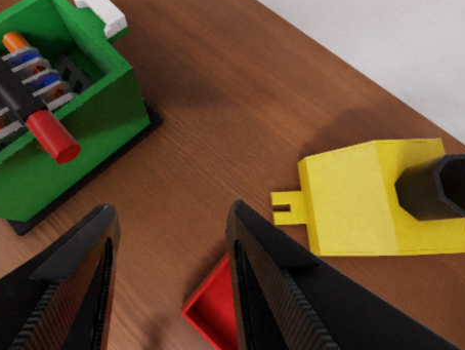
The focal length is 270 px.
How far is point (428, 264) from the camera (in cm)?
29.5
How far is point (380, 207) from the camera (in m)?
0.243
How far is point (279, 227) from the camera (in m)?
0.299
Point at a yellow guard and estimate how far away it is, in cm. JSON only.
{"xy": [432, 188], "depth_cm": 20.6}
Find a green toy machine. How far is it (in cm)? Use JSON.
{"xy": [40, 147], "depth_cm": 20.4}
